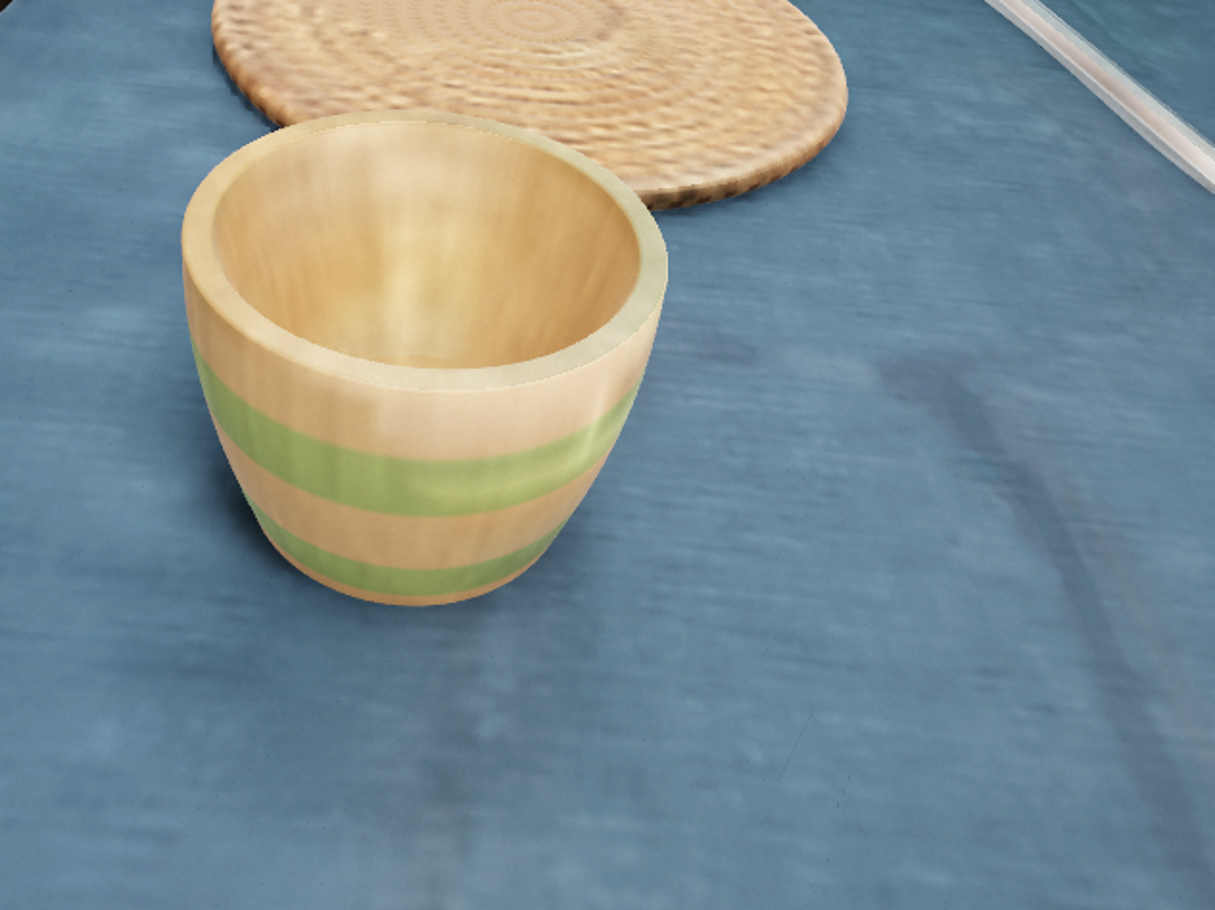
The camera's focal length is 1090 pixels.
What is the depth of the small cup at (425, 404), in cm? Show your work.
Actual span: about 6.7 cm
Endpoints: (425, 111), (425, 604)
Span in the image = 604 - 111 = 493 px
Distance = focal length * actual span / span in the image = 1090 * 6.7 / 493 = 14.8 cm
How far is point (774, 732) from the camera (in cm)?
13.8
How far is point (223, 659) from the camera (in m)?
0.14
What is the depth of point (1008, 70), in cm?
29.6
